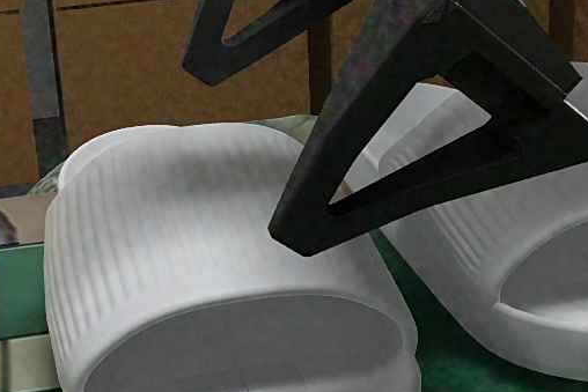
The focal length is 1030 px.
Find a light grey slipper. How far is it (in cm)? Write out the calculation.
Location: (249, 370)
Opposite edges: (48, 327), (403, 298)
Apparent size = √((403 - 48)² + (327 - 298)²) = 356 px
Actual size ≈ 10.5 cm
Distance = focal length · actual size / apparent size = 1030 · 10.5 / 356 = 30.4 cm
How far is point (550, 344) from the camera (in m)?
0.312
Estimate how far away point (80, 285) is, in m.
0.305
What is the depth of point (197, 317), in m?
0.345
